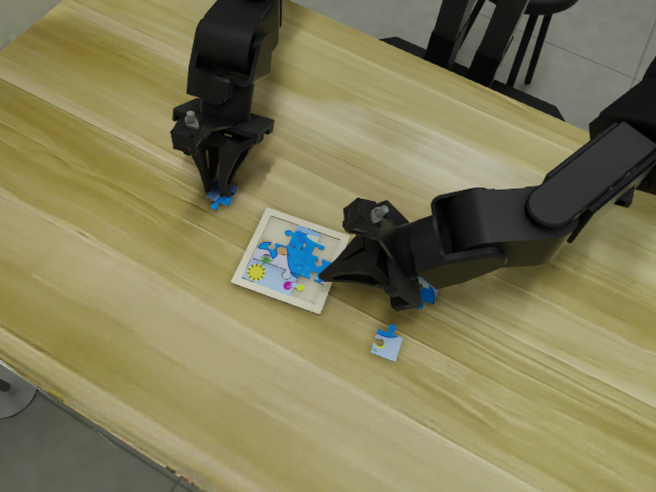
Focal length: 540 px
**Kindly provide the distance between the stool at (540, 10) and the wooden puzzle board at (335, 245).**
about 1.031 m

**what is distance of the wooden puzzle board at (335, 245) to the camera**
about 0.659 m

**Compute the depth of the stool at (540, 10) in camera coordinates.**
about 1.337 m

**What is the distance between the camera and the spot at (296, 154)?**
about 0.721 m

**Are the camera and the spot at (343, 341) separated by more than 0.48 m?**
yes

